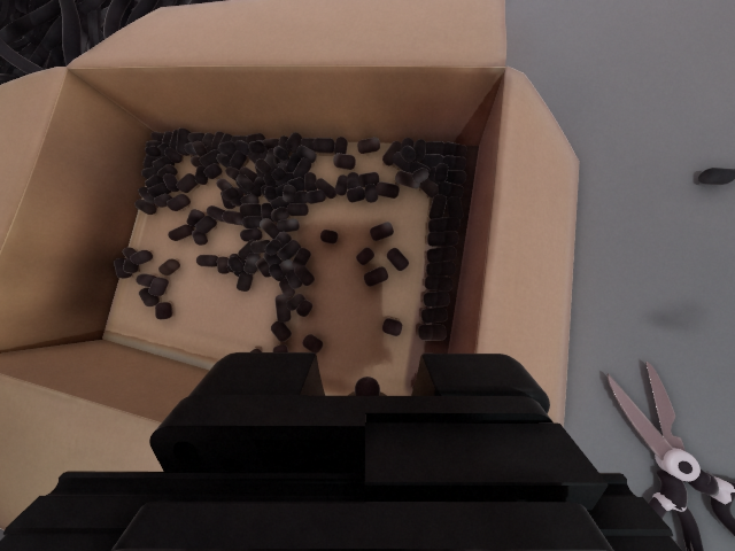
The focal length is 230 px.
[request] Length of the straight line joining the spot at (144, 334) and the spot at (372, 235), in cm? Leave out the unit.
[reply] 32.7
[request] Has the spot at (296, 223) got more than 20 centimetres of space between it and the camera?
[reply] Yes
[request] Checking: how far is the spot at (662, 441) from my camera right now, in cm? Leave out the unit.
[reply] 21.9
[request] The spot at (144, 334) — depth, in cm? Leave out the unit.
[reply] 30.7
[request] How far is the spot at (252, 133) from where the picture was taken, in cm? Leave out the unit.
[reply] 31.1
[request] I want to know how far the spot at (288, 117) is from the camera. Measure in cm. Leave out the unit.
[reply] 27.2
